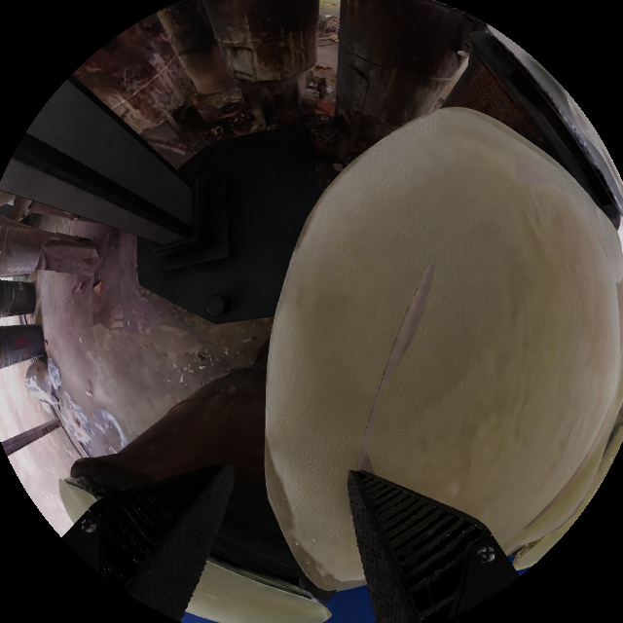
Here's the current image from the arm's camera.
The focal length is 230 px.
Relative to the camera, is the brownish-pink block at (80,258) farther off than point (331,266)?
yes

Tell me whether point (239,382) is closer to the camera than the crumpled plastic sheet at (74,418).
yes

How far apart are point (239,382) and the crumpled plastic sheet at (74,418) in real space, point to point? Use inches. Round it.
65 inches

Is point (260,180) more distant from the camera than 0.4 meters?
yes

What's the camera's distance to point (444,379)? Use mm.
80 millimeters

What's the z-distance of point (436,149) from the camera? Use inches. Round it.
3 inches

